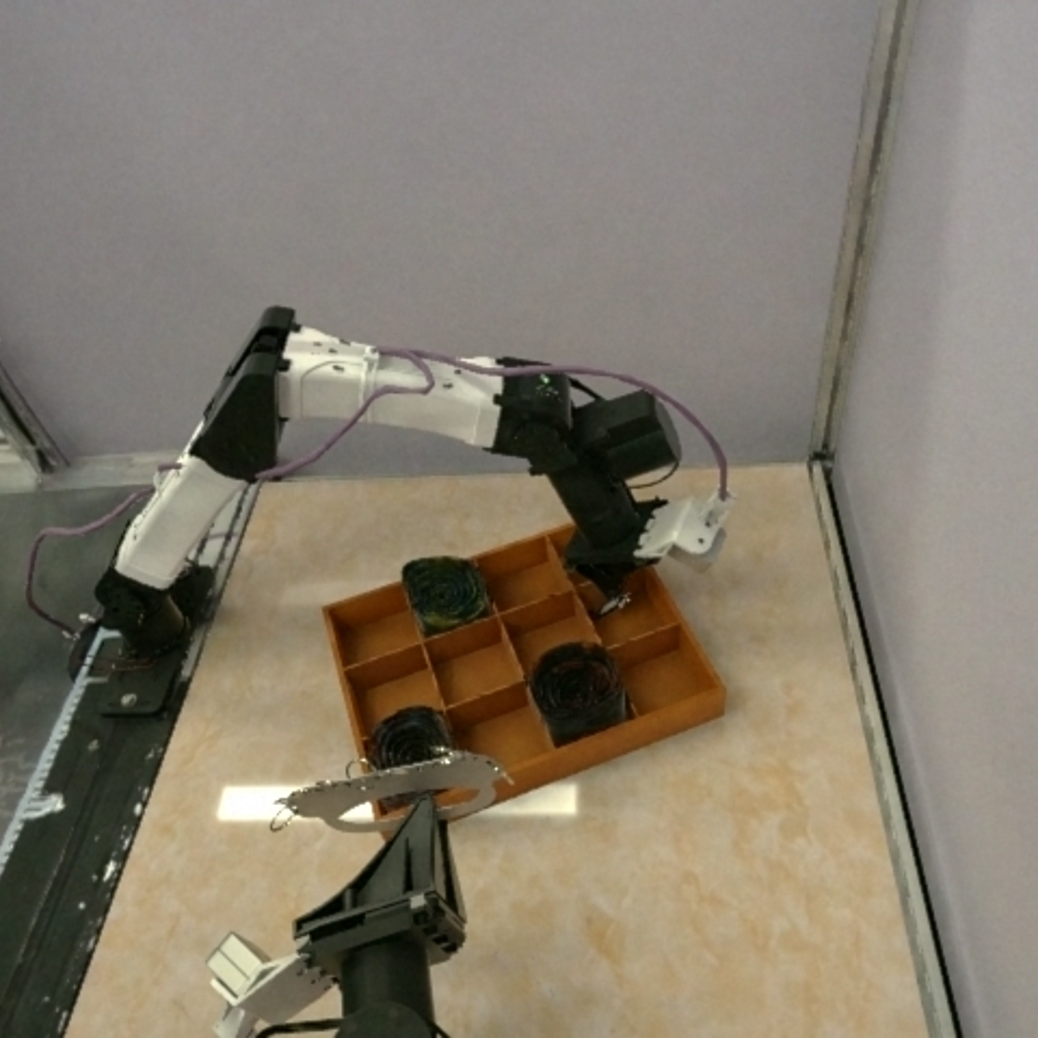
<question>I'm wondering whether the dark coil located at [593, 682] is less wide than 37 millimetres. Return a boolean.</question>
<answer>false</answer>
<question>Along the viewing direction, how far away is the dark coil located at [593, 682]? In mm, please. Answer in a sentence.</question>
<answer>The camera is 879 millimetres from the dark coil located at [593, 682].</answer>
